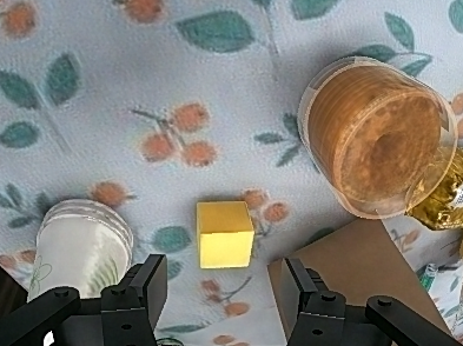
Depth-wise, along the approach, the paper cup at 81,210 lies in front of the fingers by 3.2 inches.
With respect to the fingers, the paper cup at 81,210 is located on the left.
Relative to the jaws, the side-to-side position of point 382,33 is 4.0 inches right.
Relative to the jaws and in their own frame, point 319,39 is 2.3 inches right, 4.8 inches up and 2.5 inches forward.
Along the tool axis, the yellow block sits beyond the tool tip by 3.1 inches.
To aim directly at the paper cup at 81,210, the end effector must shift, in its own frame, up.
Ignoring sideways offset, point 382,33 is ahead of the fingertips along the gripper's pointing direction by 2.6 inches.
